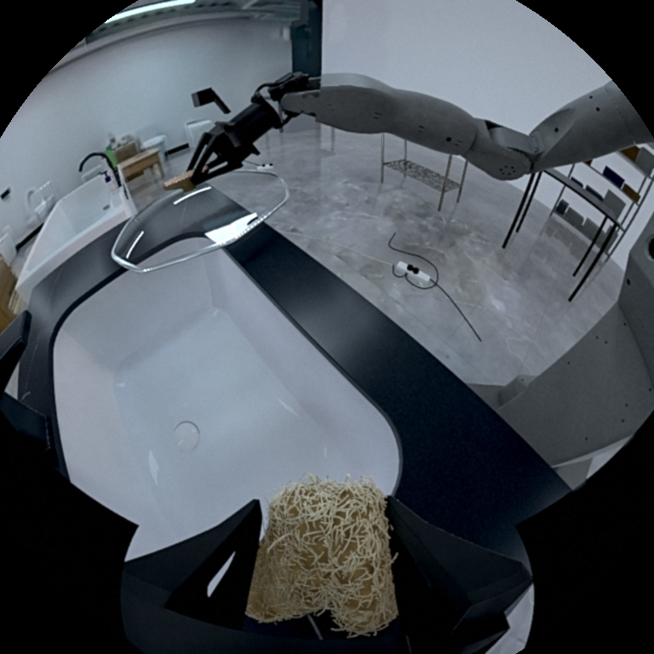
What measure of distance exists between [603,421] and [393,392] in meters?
0.35

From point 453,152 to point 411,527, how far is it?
1.730 ft

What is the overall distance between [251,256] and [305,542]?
1.003 feet

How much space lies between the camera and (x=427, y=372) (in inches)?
8.73

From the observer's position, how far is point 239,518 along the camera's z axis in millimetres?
77

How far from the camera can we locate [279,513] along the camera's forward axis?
87 millimetres

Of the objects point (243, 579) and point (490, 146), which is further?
point (490, 146)

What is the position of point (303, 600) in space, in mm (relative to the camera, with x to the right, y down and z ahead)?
(-9, 105, 59)

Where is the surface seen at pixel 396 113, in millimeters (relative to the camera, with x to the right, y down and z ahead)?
(110, -339, 305)

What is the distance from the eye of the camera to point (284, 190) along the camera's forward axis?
0.36 m

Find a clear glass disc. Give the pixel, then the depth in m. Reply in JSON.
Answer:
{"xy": [175, 217], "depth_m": 0.290}

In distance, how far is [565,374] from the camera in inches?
12.24

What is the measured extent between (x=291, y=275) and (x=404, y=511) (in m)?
0.26

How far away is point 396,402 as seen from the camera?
206 mm

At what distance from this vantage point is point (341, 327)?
0.820 feet

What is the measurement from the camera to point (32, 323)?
243mm

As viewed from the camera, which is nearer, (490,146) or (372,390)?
(372,390)

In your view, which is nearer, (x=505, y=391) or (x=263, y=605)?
(x=263, y=605)
